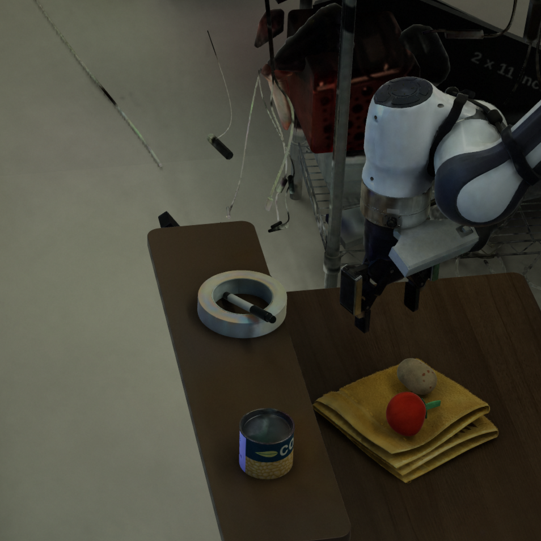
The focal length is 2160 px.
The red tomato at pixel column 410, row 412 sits 2.72 metres from the camera.
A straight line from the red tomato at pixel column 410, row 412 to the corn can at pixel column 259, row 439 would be 0.29 metres long.
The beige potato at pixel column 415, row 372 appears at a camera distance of 2.80 metres.
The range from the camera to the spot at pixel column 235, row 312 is 2.77 metres.
